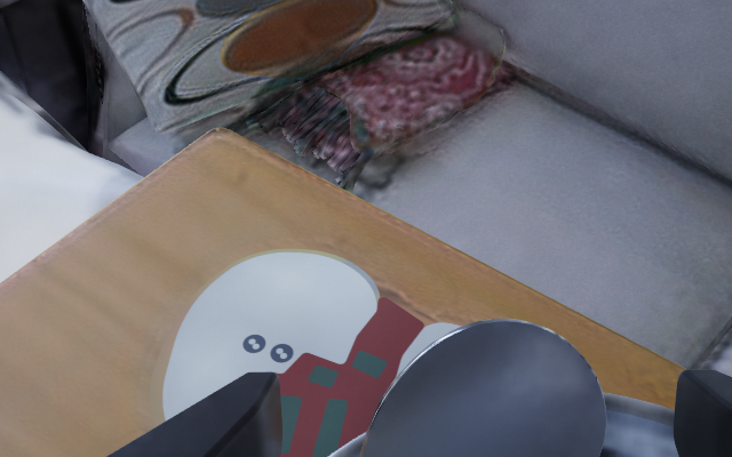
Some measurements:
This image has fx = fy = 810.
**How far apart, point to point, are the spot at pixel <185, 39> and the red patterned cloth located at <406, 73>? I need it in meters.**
About 0.320 m.

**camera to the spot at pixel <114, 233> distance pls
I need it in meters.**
0.311 m, roughly.

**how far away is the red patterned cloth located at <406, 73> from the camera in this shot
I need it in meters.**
The red patterned cloth located at <406, 73> sits about 1.191 m away.

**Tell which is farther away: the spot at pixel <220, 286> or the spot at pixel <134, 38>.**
I think the spot at pixel <134, 38>.

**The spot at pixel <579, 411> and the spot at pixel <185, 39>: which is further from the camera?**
The spot at pixel <185, 39>, by depth.

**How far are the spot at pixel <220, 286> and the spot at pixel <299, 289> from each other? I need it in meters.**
Somewhere around 0.029 m.

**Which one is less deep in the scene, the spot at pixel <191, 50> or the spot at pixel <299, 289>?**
That's the spot at pixel <299, 289>.

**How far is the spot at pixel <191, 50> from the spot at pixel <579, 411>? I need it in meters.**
It's about 1.036 m.

